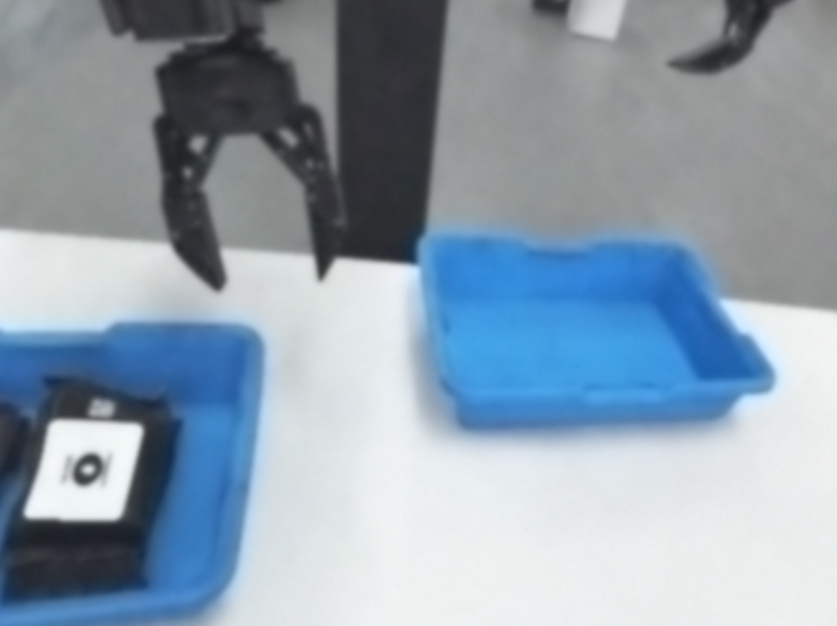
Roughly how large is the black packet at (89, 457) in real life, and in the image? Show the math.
Physical size: about 12.1 cm
Edges: (70, 558), (104, 384)
Size in the image = sqrt((104 - 70)^2 + (558 - 384)^2) = 177 px
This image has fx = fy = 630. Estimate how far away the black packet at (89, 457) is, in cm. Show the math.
Distance from the camera = focal length * physical size / size in the image = 630 * 12.1 / 177 = 43.1 cm
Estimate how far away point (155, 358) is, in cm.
51.8
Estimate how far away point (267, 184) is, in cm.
225.9
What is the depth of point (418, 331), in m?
0.671
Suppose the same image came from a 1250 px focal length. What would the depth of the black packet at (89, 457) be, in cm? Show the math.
Distance from the camera = focal length * physical size / size in the image = 1250 * 12.1 / 177 = 85.5 cm
